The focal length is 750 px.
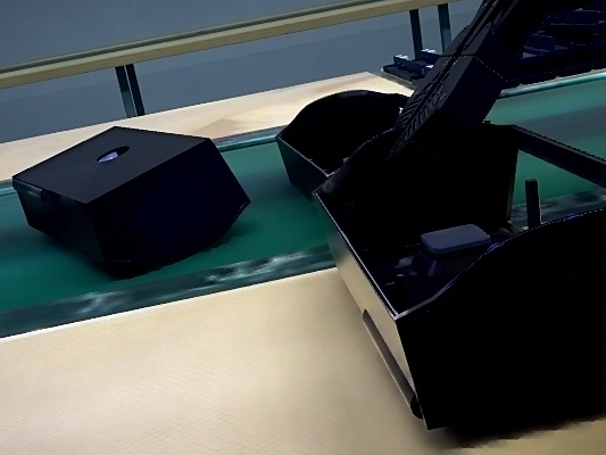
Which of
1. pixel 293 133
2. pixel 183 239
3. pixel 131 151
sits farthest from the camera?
pixel 293 133

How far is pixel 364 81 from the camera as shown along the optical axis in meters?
1.252

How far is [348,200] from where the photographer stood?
44.5 centimetres

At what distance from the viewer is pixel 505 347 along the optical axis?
0.899ft

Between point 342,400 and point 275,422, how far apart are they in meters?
0.031

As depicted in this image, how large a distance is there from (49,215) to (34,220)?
5.5 cm

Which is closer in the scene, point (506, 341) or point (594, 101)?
point (506, 341)

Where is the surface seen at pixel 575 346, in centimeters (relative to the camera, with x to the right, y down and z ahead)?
(10.0, 4.4, 27.8)

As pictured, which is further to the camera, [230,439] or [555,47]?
[555,47]

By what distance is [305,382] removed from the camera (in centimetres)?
35.1

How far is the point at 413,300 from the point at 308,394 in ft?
0.258

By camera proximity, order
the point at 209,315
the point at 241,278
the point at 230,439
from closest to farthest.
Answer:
the point at 230,439, the point at 209,315, the point at 241,278

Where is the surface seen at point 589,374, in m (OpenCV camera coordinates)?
(0.107, 0.055, 0.284)

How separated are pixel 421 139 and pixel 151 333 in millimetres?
189

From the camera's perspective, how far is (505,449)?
28.1 cm

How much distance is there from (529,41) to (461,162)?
68.9 centimetres

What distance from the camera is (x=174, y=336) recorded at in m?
0.423

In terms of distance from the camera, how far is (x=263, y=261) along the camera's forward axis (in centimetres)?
51.9

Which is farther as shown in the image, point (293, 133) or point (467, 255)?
point (293, 133)

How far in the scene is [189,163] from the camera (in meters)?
0.567

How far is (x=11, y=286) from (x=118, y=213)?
117 mm

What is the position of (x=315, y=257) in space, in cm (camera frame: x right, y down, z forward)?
(0.8, 2.0, 50.9)

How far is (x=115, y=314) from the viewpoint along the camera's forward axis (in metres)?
0.468
